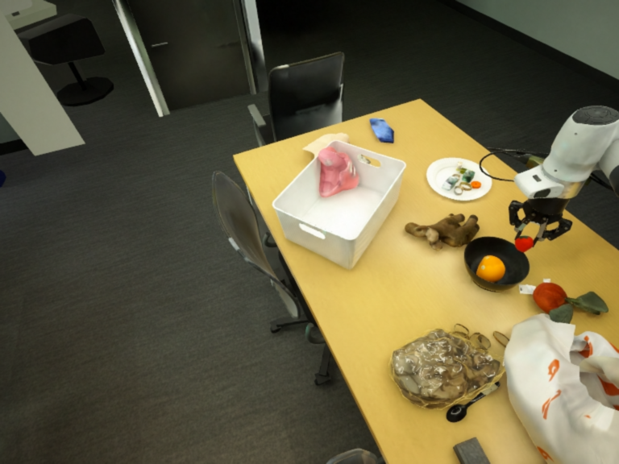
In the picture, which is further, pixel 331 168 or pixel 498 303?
pixel 331 168

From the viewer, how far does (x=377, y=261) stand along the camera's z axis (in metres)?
1.147

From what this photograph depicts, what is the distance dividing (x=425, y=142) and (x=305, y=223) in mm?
755

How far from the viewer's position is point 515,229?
3.088 ft

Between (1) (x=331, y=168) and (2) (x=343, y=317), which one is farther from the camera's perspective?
(1) (x=331, y=168)

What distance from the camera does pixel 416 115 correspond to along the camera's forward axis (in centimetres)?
166.4

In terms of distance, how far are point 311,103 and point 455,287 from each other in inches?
44.66

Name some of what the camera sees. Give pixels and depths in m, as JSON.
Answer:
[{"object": "white plate", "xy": [438, 175], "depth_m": 1.388}, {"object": "chair", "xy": [236, 209], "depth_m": 1.280}, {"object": "white plastic bin", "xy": [322, 222], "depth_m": 1.266}]

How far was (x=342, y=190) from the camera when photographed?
1.352 metres

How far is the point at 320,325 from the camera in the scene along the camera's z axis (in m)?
1.016

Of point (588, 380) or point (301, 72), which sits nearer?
point (588, 380)

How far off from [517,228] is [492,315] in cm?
24.8

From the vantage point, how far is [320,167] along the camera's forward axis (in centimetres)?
128.3

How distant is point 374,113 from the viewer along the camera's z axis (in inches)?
66.68

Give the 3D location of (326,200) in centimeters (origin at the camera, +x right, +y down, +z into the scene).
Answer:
(5.9, -11.4, 133.7)

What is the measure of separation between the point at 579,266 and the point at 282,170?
3.375ft

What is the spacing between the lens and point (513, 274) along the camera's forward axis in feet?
3.506

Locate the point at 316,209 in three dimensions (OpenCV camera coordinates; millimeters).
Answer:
(24, -78, 1308)
